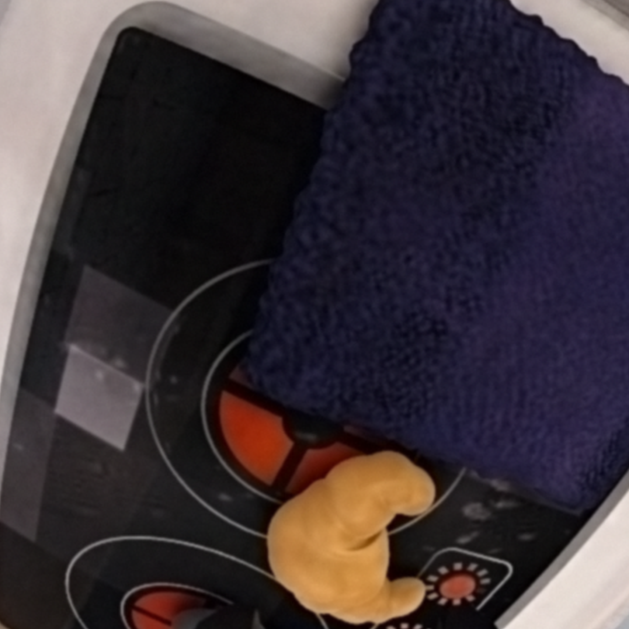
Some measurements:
distance from camera to the purple cloth near (447, 310)? 11 centimeters.
In this image, is the orange yellow croissant near (343, 518) over 5 centimeters away from the camera? Return a boolean. True
If I'm looking through this camera, how far away is the spot at (301, 459)? 14 centimeters.
